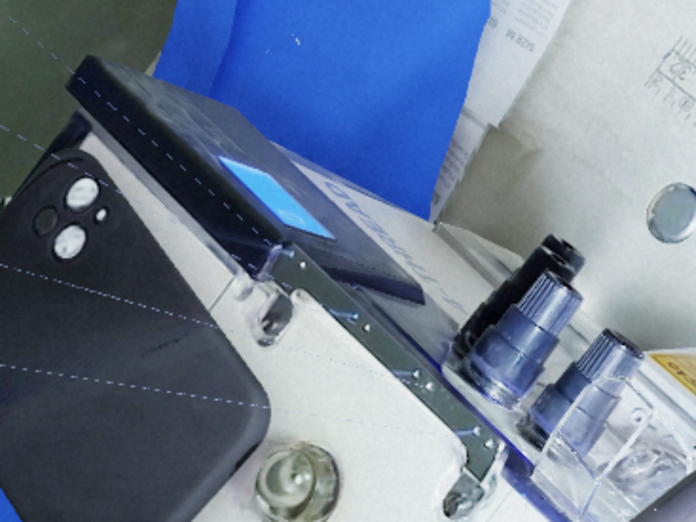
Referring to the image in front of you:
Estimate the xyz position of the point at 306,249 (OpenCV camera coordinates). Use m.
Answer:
(-0.014, -0.004, 1.044)

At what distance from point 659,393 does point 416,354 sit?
0.424 ft

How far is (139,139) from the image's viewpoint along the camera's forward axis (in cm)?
108.6

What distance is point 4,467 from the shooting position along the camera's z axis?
42.37 inches

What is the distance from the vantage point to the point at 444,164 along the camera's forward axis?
133.8 centimetres

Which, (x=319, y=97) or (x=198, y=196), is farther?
(x=319, y=97)

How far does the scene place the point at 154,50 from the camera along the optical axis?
6.346 feet

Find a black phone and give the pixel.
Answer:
(69,456)

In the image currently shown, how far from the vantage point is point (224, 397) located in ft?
3.368

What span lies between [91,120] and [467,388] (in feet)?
0.618

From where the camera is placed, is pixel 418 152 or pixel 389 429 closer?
pixel 389 429

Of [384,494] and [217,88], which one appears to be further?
[217,88]

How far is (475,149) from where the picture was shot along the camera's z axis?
4.368 feet

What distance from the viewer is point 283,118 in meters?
1.395

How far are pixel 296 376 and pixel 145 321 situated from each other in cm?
6.3

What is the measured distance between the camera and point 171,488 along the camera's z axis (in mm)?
1029

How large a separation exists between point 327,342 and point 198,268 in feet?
0.217

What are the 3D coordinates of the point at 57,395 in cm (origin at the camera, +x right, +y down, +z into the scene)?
(-9.9, 4.6, 107.1)
